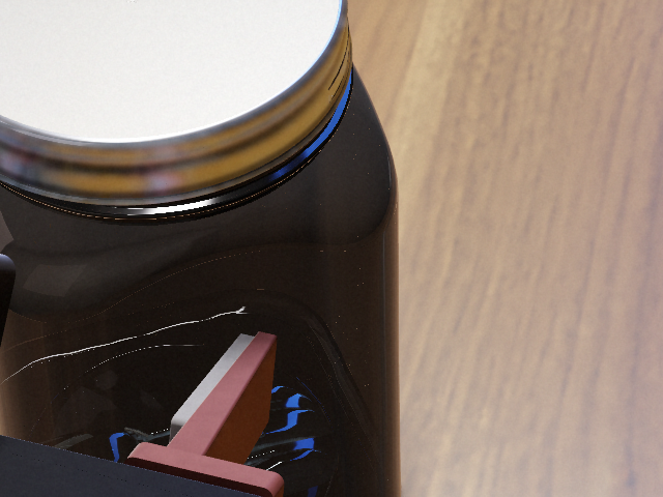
The depth of the spot at pixel (274, 349) is 56 cm.
The distance between the lens and the spot at pixel (522, 318) is 68 cm.
The scene depth at the spot at pixel (546, 331) is 68 cm.
The depth of the spot at pixel (260, 134) is 54 cm.
Ranking the spot at pixel (223, 151) and the spot at pixel (406, 315) by depth, the farther comes out as the spot at pixel (406, 315).
A string stretched from the spot at pixel (223, 151) to the spot at pixel (522, 318) would measure 16 cm.
